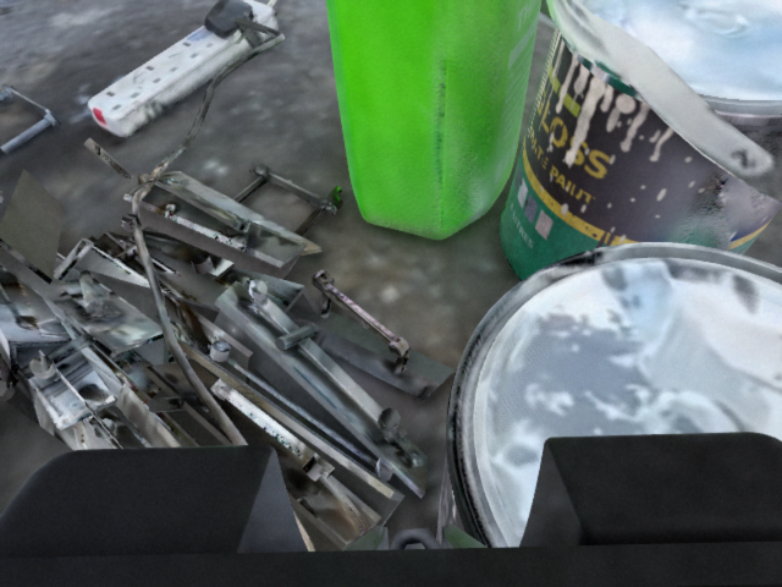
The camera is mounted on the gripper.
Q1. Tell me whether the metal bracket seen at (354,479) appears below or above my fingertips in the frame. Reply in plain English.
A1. In the frame, the metal bracket seen at (354,479) is above the fingertips.

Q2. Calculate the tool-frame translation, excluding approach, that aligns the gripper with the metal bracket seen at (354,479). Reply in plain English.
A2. In gripper coordinates, pointing the fingers straight at the metal bracket seen at (354,479) calls for a shift of 27mm left and 127mm down.

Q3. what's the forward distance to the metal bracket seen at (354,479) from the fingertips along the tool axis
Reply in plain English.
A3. Measured along the approach axis, the fingertips are short of the metal bracket seen at (354,479) by 146mm.

